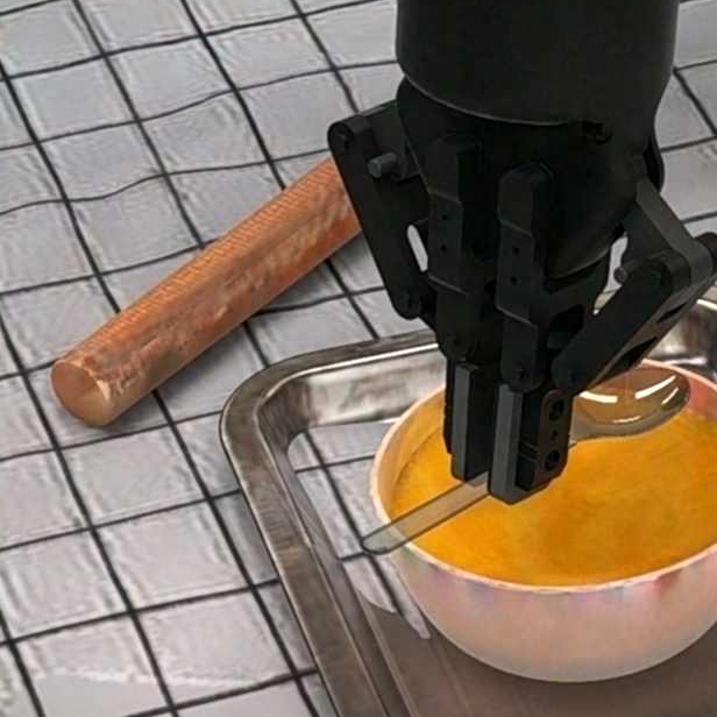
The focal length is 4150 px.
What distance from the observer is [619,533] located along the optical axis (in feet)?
3.922

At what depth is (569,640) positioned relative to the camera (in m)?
1.168

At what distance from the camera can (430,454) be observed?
1232 mm

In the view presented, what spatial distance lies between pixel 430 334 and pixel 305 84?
19.6 centimetres

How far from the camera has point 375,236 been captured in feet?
3.814

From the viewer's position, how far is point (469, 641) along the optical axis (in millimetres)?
1187

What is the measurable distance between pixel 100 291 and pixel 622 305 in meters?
0.335

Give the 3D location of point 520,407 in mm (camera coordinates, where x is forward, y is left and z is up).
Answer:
(1150, -45, -14)

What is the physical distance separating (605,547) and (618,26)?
181mm

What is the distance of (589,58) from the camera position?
1.077m

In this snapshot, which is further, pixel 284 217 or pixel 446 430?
pixel 284 217

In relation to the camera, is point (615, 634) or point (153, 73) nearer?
point (615, 634)

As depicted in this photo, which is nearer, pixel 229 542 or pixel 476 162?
pixel 476 162

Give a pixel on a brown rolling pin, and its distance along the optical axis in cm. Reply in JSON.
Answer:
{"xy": [148, 334], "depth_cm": 133.9}

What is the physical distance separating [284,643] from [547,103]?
0.747ft

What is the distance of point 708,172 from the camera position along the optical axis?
1.442 meters

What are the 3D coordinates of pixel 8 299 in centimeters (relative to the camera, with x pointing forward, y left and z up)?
(140.2, 11.8, 2.0)

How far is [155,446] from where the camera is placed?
132.6 centimetres
